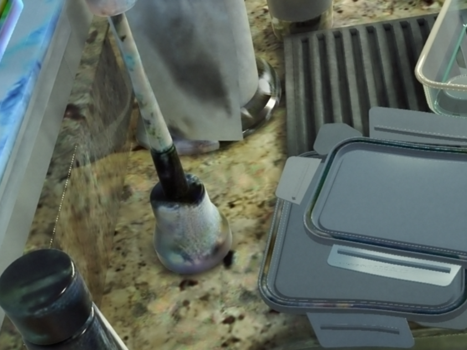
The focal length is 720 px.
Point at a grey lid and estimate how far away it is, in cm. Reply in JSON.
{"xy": [416, 191], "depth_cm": 63.4}
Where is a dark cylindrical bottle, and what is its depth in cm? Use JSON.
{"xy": [55, 328], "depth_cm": 41.7}
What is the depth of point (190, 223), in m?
0.630
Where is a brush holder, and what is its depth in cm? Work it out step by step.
Pixel: (198, 240)
Edges: (153, 235), (222, 213)
Span in pixels = sqrt((222 - 153)^2 + (235 - 213)^2) = 72 px
Actual span: about 6.7 cm
Distance from the camera = focal length * actual span / span in pixels = 720 * 6.7 / 72 = 67.0 cm
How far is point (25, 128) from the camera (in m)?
0.562
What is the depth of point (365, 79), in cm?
78.2
